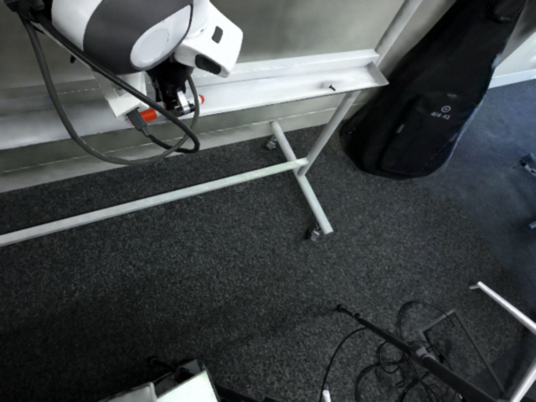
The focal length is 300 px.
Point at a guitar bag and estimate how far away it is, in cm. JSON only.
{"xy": [400, 117], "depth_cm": 120.9}
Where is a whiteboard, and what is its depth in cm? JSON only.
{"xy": [239, 91], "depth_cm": 60.5}
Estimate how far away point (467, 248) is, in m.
1.418
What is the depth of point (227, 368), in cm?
97.3
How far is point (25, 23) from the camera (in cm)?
21.2
